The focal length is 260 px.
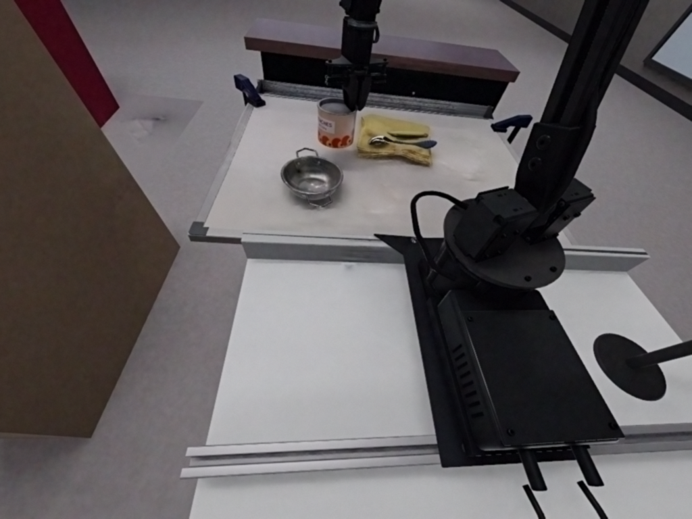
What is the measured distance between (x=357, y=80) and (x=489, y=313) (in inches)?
14.85

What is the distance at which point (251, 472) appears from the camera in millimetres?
197

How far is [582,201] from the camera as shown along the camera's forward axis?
7.67 inches

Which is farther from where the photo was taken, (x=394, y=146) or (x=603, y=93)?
(x=394, y=146)

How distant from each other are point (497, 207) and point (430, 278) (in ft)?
0.367

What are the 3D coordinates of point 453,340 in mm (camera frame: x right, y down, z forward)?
(94, 71, 230)

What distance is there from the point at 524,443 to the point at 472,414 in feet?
0.119

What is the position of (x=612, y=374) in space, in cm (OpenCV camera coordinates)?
(30.2, 13.0, 29.8)

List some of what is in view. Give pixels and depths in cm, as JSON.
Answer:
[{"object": "yellow folded cloth", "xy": [378, 122], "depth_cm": 56.8}, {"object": "silver metal bowl", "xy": [294, 174], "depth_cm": 44.5}, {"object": "tin can", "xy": [335, 112], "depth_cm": 42.5}]

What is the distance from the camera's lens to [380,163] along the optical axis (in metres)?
0.507

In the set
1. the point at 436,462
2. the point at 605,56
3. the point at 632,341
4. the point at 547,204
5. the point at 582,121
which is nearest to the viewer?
the point at 605,56

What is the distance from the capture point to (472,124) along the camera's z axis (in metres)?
0.648

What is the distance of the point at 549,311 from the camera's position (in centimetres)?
23.0

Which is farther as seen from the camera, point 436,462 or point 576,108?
point 436,462

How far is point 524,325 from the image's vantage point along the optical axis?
0.219m

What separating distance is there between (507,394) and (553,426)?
32 mm

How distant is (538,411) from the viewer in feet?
0.593

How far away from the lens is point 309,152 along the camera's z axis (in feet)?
1.652
